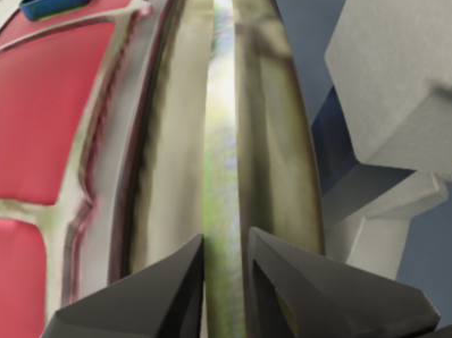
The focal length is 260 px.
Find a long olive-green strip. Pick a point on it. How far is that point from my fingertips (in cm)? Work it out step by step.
Where the fingertips would meet: at (226, 243), depth ≈ 10.7 cm
Long olive-green strip: at (231, 310), depth ≈ 9.5 cm
Ahead = object depth - fingertip depth = 9.5 - 10.7 = -1.2 cm
Right of the fingertips ≈ 0.2 cm
Down from the fingertips ≈ 2.5 cm
Distance = √(ahead² + right² + down²) = √((-1.2)² + 0.2² + 2.5²) = 2.8 cm
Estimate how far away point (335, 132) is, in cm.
29.2
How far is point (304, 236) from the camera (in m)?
0.151
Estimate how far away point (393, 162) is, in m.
0.209
